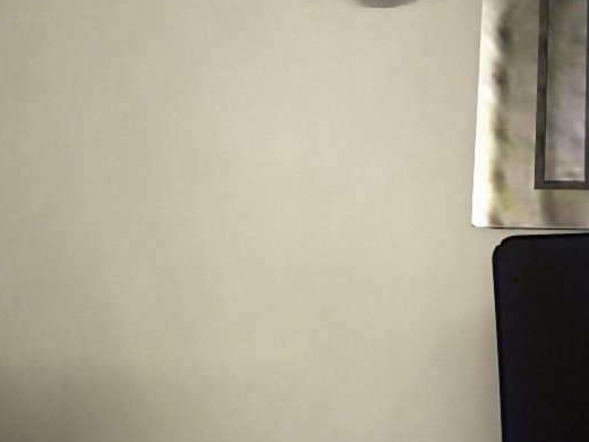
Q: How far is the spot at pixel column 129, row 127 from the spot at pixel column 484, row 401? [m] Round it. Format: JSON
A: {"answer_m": 0.20}
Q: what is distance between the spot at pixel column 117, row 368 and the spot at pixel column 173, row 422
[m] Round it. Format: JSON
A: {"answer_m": 0.04}
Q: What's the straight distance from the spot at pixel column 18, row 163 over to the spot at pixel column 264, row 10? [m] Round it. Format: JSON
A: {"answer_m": 0.13}
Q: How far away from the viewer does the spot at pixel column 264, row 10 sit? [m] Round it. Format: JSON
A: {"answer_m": 0.51}
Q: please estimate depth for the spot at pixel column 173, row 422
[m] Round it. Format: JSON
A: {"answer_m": 0.46}
